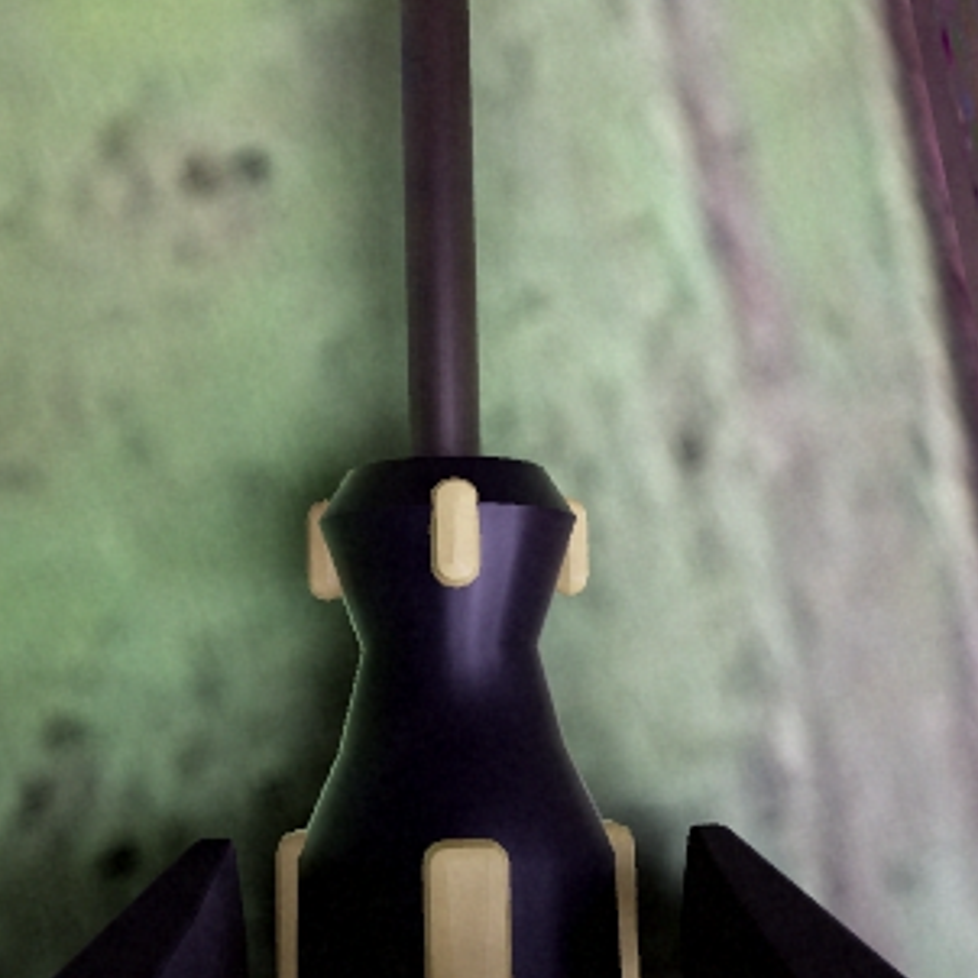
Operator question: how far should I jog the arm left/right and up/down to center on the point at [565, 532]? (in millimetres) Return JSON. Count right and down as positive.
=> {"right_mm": 8, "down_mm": -30}
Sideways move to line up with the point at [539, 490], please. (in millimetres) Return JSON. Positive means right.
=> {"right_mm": 6}
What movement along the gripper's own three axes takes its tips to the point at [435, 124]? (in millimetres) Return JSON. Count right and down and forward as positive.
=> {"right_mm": -1, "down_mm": -57, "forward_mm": 27}
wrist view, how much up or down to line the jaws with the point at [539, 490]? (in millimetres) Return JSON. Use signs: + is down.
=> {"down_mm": -34}
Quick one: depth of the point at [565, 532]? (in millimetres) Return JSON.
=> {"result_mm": 107}
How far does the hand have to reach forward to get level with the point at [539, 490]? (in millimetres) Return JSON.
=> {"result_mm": 6}
